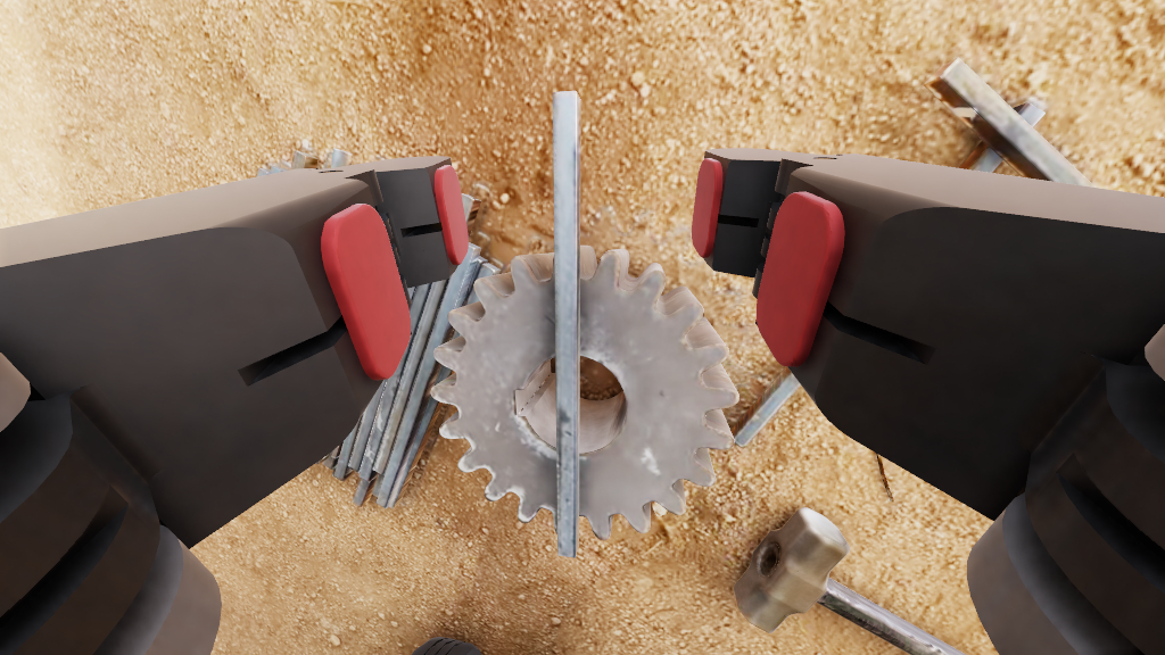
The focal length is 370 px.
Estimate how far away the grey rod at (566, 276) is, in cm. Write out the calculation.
Physical span ≈ 25.1 cm
Opposite edges: (566, 90), (566, 556)
Span in pixels = 556 - 90 = 466 px
Distance = focal length * physical span / span in pixels = 370 * 25.1 / 466 = 19.9 cm
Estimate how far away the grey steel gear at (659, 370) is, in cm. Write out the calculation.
Physical span ≈ 13.7 cm
Opposite edges: (658, 503), (660, 265)
Span in pixels = sqrt((660 - 658)^2 + (503 - 265)^2) = 238 px
Distance = focal length * physical span / span in pixels = 370 * 13.7 / 238 = 21.3 cm
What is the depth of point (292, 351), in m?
0.06
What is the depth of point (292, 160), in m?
0.29
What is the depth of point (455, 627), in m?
0.38
